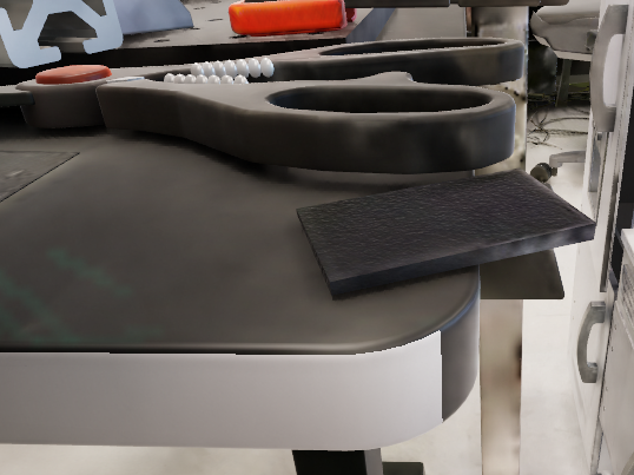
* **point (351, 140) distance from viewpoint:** 4.2 inches
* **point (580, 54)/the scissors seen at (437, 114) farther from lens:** Point (580, 54)
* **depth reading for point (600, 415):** 28.1 inches
